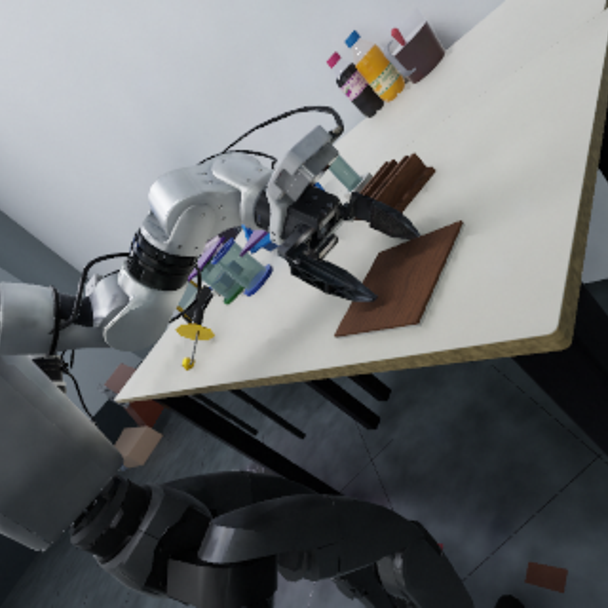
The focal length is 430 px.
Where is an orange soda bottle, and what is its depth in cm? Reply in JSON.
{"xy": [375, 59], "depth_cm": 89.5}
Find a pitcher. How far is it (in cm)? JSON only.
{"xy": [415, 44], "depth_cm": 81.4}
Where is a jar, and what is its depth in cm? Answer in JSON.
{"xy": [230, 255], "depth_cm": 71.1}
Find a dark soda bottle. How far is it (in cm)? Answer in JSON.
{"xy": [346, 69], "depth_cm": 93.9}
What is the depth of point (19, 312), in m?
0.38
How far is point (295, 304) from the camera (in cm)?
53.7
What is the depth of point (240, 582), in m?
0.46
